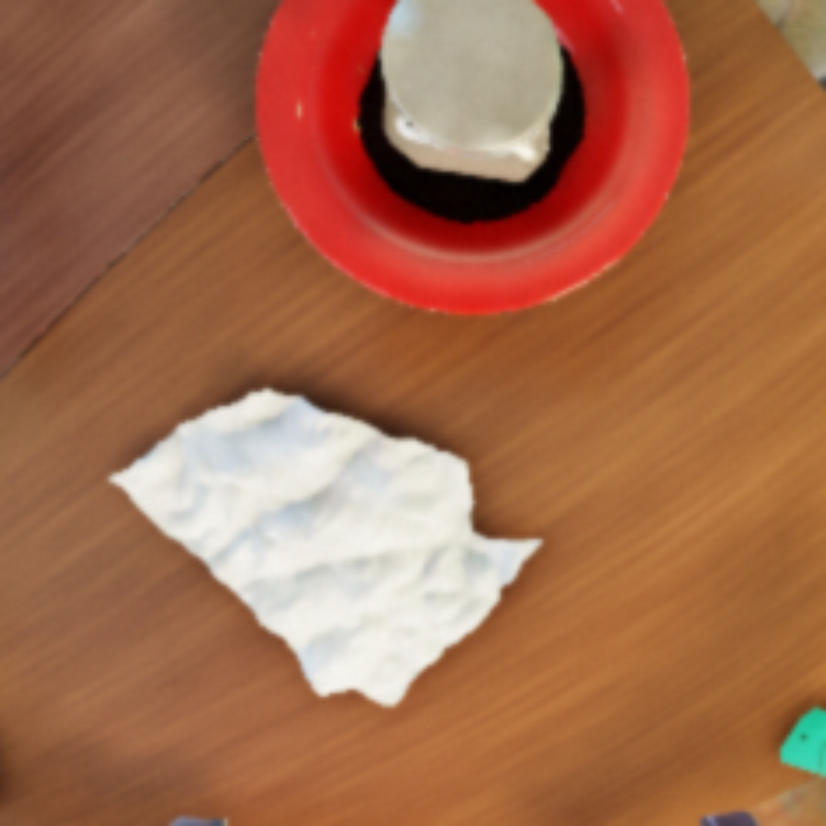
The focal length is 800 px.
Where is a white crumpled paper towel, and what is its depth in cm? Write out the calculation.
Pixel: (393, 547)
Endpoints: (226, 406), (454, 643)
Span in pixels = sqrt((454 - 226)^2 + (643 - 406)^2) = 329 px
Real span: about 13.3 cm
Distance = focal length * real span / span in pixels = 800 * 13.3 / 329 = 32.3 cm
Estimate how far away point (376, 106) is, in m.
0.293
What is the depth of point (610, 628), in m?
0.318
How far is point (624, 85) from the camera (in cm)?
27.2
